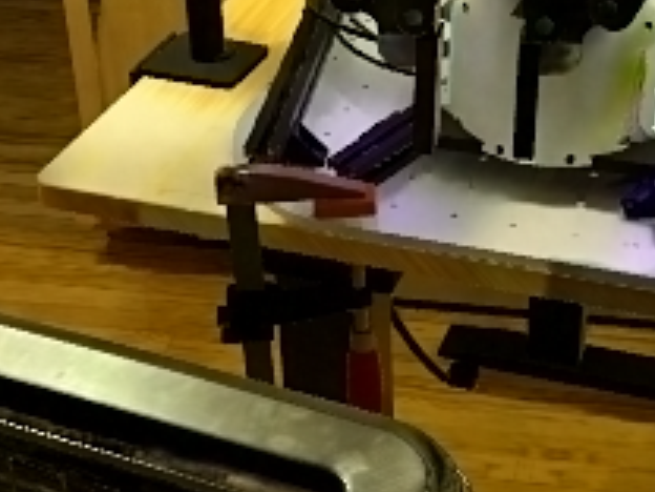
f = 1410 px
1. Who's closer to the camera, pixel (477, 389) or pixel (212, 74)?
pixel (212, 74)
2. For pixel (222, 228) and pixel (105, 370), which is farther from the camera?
pixel (222, 228)
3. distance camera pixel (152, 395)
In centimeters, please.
44.1
